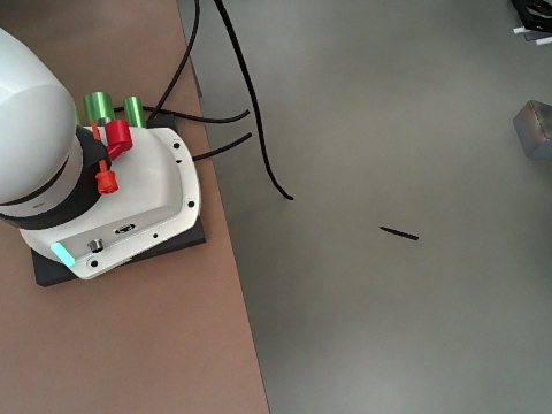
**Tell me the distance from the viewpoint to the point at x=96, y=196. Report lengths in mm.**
611 millimetres

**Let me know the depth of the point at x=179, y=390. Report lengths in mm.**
689 millimetres

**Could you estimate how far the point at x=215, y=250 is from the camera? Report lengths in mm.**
737 millimetres

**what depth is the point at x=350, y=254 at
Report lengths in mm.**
1464 millimetres

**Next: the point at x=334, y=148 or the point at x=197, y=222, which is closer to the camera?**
the point at x=197, y=222

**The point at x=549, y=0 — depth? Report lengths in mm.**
1663 millimetres

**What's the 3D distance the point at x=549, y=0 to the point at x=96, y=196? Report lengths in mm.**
1531 millimetres

